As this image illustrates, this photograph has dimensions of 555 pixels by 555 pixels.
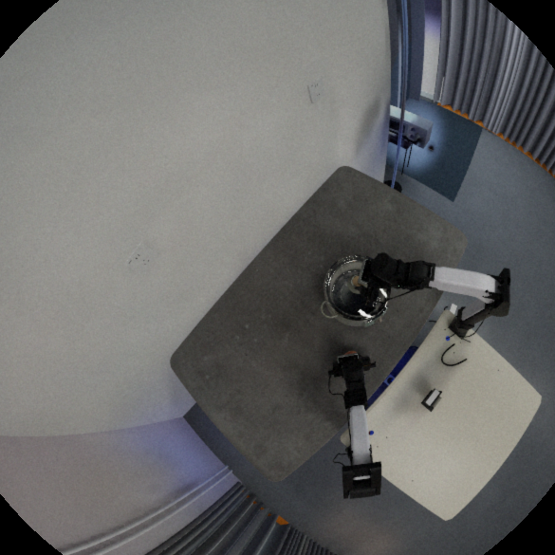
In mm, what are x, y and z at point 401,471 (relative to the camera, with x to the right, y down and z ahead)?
(481, 742, 625)

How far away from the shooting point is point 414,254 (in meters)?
0.92

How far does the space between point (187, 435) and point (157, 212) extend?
5.629ft

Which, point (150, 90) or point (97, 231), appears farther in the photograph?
point (97, 231)

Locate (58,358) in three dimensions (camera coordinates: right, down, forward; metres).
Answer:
(-0.738, 0.275, 0.540)

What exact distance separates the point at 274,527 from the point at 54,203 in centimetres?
224.1

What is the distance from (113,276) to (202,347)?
1.846ft

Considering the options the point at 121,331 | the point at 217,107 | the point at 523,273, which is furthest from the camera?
the point at 523,273

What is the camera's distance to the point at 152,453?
108.2cm

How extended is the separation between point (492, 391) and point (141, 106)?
4.784ft

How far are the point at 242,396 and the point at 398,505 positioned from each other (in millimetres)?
1558

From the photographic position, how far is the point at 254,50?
45.9 centimetres

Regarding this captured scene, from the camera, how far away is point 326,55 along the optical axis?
618mm

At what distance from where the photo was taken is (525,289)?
1.25 m

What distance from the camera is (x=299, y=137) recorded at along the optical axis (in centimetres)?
83.0

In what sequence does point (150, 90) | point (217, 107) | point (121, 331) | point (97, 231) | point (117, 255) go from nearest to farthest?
point (150, 90)
point (97, 231)
point (217, 107)
point (117, 255)
point (121, 331)

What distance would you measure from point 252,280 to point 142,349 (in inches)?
22.83

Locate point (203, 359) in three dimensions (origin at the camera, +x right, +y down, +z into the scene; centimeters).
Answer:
(-33.4, 37.1, 101.4)

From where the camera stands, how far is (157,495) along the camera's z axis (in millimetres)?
807

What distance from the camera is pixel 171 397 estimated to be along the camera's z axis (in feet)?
4.33

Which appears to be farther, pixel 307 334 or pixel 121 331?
pixel 307 334

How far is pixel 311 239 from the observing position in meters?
1.07

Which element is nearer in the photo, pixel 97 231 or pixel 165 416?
pixel 97 231
